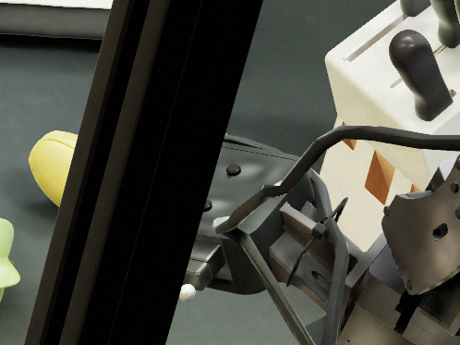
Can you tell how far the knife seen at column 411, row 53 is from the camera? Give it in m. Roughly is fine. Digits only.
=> 1.6
